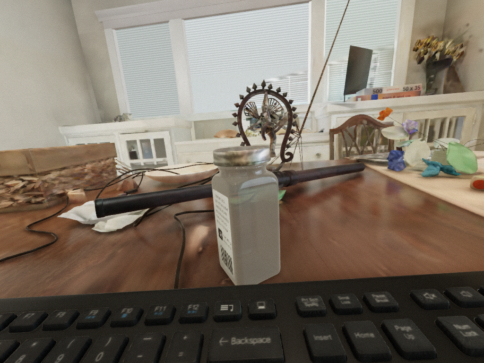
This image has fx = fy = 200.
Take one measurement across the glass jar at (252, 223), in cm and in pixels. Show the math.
Actual size ~ 5.3 cm
Opposite edges: (216, 226), (279, 221)
Apparent size = sqrt((279 - 216)**2 + (226 - 221)**2) = 63 px
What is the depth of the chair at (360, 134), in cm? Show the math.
Actual size ~ 25.2 cm
Opposite edges: (357, 114), (363, 152)
Apparent size = sqrt((363 - 357)**2 + (152 - 114)**2) = 38 px
Distance from the camera = focal length * actual size / apparent size = 200 * 25.2 / 38 = 132.6 cm
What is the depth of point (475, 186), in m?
0.309
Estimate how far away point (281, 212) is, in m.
0.294
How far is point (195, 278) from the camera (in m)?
0.170
